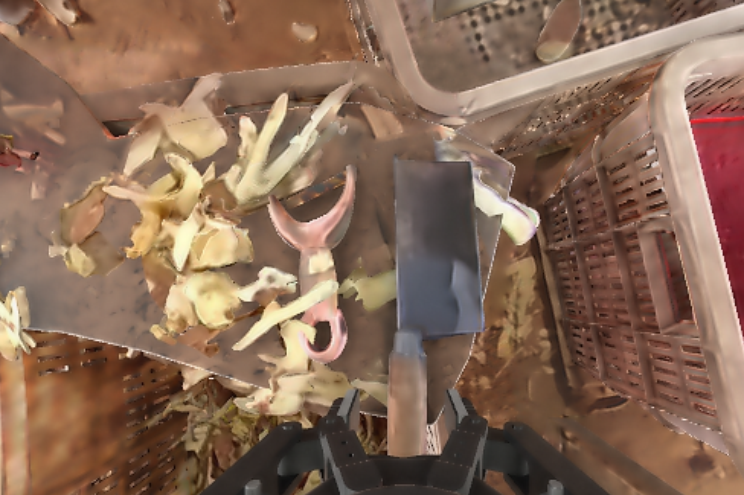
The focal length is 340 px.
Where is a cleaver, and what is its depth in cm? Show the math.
Location: (427, 270)
Endpoints: (396, 305), (483, 307)
Size in the image = √((483 - 396)² + (307 - 305)²) = 87 px
Physical size ≈ 6.4 cm
Depth = focal length · physical size / size in the image = 340 · 6.4 / 87 = 25.0 cm
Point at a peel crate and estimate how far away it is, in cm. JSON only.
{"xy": [25, 477], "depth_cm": 27.0}
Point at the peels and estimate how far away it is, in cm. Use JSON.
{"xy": [182, 239], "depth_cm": 23.2}
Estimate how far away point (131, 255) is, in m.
0.24
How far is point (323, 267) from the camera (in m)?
0.23
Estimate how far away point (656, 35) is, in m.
0.28
